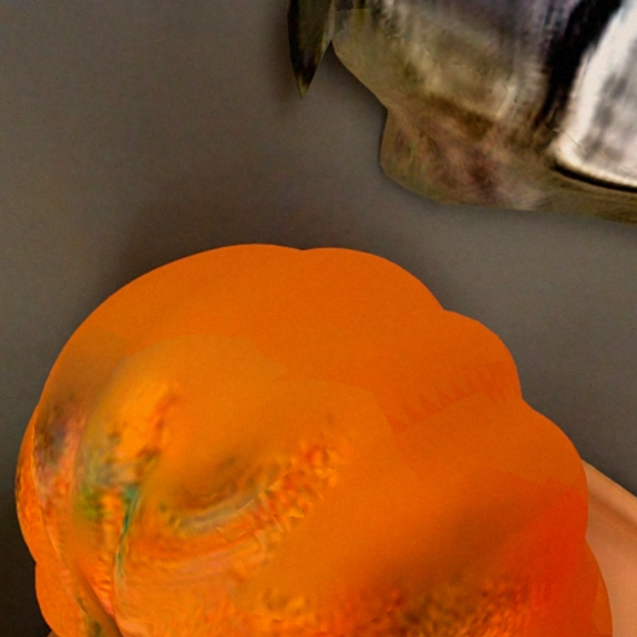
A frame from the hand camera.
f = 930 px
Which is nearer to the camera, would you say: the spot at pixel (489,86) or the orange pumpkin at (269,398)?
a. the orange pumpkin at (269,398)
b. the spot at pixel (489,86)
a.
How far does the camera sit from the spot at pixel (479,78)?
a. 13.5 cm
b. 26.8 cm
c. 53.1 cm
a.
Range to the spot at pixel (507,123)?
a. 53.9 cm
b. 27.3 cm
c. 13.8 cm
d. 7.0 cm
c.
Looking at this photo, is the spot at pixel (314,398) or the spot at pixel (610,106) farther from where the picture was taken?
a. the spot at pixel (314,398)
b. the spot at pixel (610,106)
b.
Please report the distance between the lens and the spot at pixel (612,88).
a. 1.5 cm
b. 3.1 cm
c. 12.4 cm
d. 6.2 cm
c.
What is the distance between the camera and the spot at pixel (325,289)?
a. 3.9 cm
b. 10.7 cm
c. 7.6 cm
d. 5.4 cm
b.
